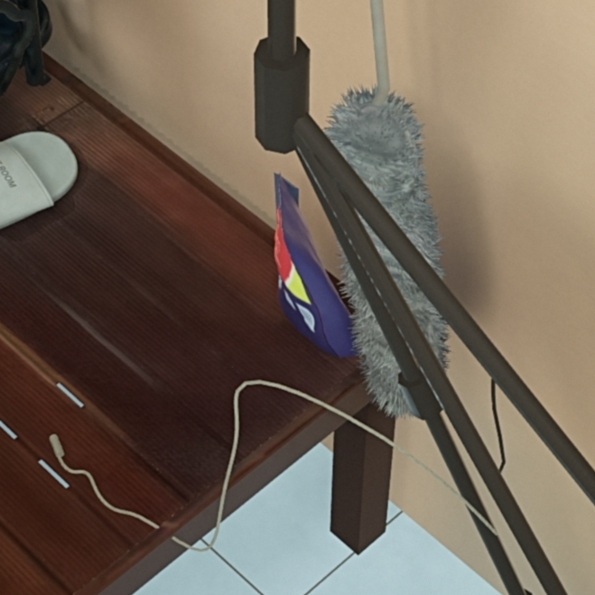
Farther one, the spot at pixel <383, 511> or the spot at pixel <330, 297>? the spot at pixel <383, 511>
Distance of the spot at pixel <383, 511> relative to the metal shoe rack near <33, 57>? 0.69 metres
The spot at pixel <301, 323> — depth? 1.82 metres
